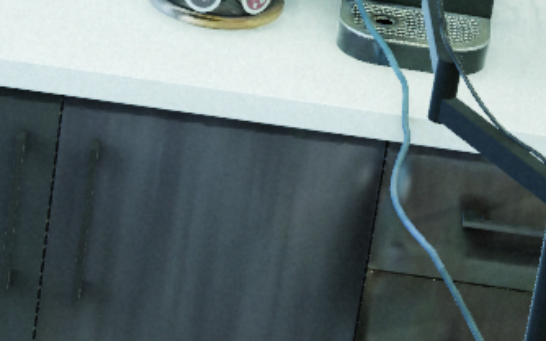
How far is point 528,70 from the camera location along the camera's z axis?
4404 millimetres

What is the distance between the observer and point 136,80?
422.4 cm

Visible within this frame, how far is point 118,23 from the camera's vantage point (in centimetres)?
436.0

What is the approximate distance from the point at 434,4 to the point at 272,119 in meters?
0.520

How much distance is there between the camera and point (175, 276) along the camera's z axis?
4.358 metres

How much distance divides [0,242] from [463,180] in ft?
1.990

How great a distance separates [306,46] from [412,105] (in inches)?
7.70

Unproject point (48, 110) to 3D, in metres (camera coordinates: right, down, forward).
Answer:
(-0.286, -0.077, 4.260)

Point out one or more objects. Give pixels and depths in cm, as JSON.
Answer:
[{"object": "cabinet door", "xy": [210, 279], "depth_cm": 435.8}, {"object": "drip tray", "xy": [357, 51], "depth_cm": 435.5}]

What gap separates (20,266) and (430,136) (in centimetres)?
56.9

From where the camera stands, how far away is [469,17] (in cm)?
443.8

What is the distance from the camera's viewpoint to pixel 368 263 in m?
4.337

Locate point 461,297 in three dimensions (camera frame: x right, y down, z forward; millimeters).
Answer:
(246, 166, 4353)

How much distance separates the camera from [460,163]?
4268mm

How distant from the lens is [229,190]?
14.104ft
